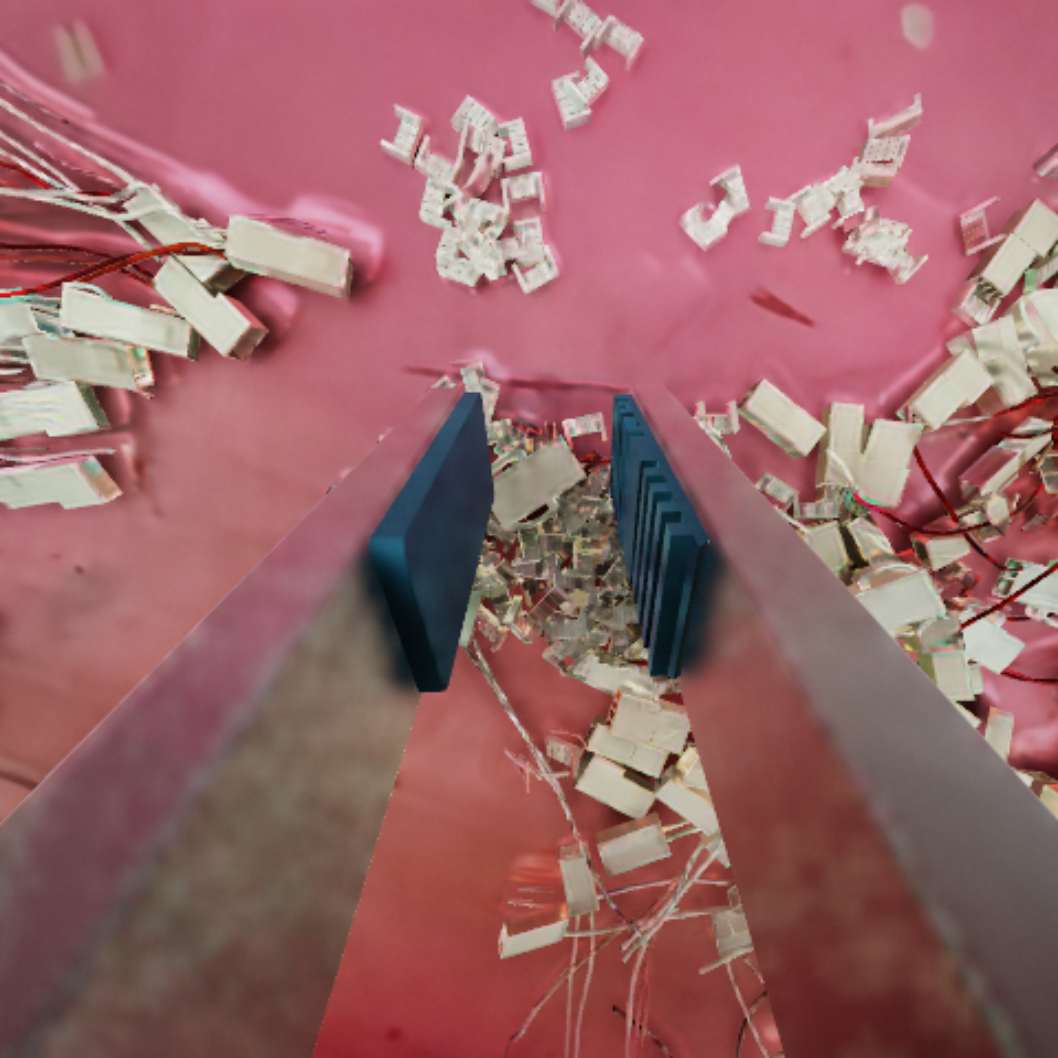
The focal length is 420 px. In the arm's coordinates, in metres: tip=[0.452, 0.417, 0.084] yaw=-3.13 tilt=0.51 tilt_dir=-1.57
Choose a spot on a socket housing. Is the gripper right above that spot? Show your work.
Socket housing: pixel (1008, 265)
Where the gripper would land: (553, 458)
Error right in the picture: about 0.132 m
Error up in the picture: about 0.052 m
Picture right, in the arm's axes = (cos(yaw), sin(yaw)) = (cos(-3.13), sin(-3.13)) = (-1.000, -0.012)
Picture up, in the arm's axes = (-sin(yaw), cos(yaw)) = (0.012, -1.000)
Move = error right * picture right + error up * picture up = 0.132 * (-1.000, -0.012) + 0.052 * (0.012, -1.000) = (-0.131, -0.054) m
Target = tip + move = (0.452, 0.417) + (-0.131, -0.054) = (0.321, 0.363) m
Distance to move = sqrt((-0.131)^2 + (-0.054)^2) = 0.142 m
Lined up (within 0.02 m)? 0.142 >= 0.02, so no
